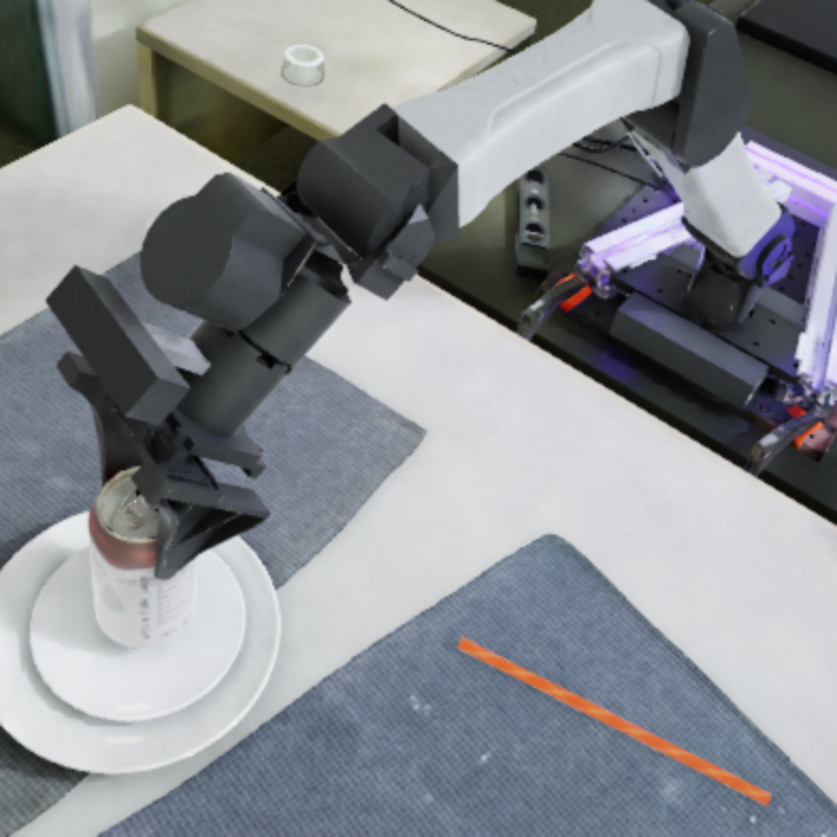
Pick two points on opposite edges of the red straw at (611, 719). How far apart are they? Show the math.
True size ≈ 22.5 cm
Opposite edges: (460, 643), (770, 800)
Apparent size = √((770 − 460)² + (800 − 643)²) = 347 px
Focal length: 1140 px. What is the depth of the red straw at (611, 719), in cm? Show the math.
Depth = focal length × true size / apparent size = 1140 × 22.5 / 347 = 73.9 cm
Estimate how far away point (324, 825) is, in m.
0.697
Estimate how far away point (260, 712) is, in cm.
74.6
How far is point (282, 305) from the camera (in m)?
0.612
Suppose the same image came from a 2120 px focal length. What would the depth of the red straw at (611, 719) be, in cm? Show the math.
Depth = focal length × true size / apparent size = 2120 × 22.5 / 347 = 137.5 cm
